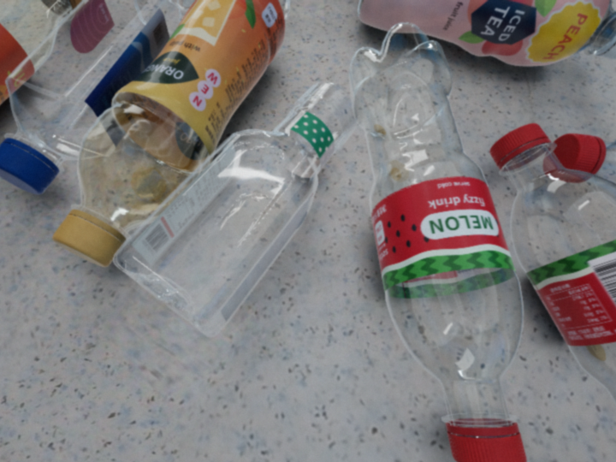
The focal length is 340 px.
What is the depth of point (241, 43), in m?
0.204
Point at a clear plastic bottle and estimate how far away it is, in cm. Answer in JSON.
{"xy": [260, 174], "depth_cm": 16.8}
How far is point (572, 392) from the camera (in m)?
0.192
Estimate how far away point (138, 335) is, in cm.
19.0
